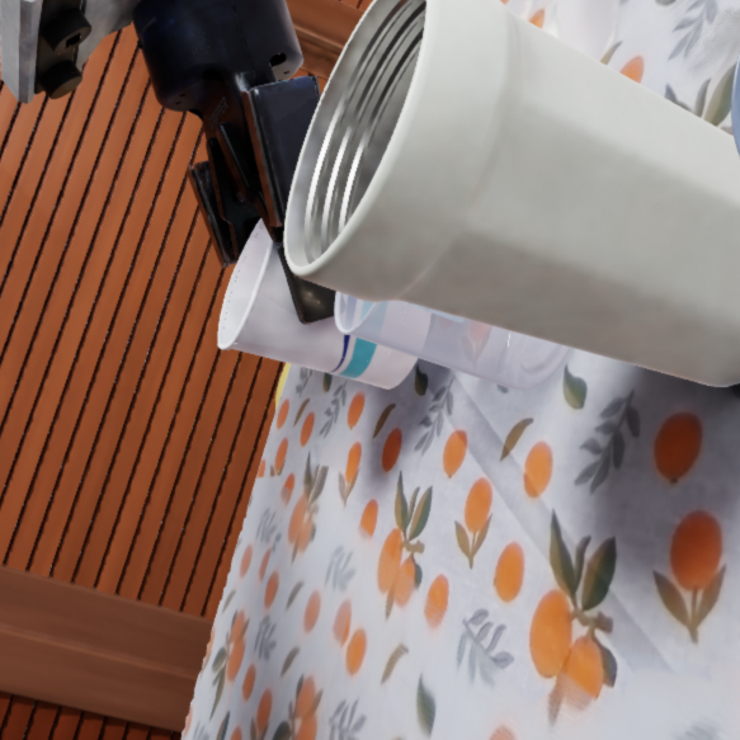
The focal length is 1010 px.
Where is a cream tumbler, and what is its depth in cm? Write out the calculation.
Position in the image: (634, 267)
Opposite edges: (520, 333), (588, 55)
Apparent size = sqrt((588 - 520)^2 + (333 - 55)^2) = 286 px
Physical size ≈ 7.5 cm
Distance = focal length * physical size / apparent size = 1010 * 7.5 / 286 = 26.5 cm
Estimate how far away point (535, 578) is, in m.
0.36
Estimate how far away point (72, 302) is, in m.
1.13
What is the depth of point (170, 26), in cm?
46.6
